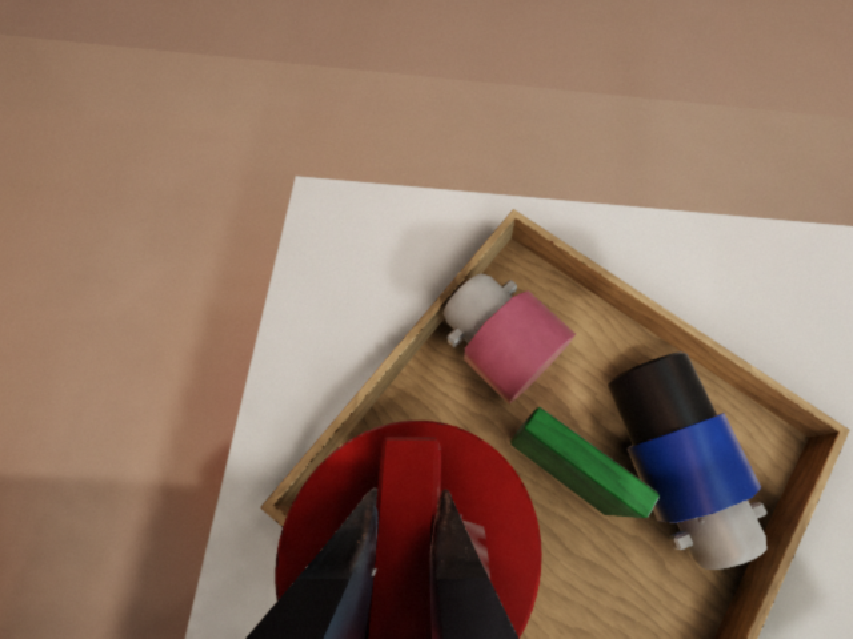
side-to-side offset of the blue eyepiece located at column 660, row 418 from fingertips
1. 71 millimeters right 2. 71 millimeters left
1. 71 millimeters right
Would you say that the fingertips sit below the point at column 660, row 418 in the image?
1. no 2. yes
2. yes
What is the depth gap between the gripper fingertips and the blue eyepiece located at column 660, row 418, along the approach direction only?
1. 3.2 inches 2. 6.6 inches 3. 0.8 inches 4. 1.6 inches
4. 1.6 inches
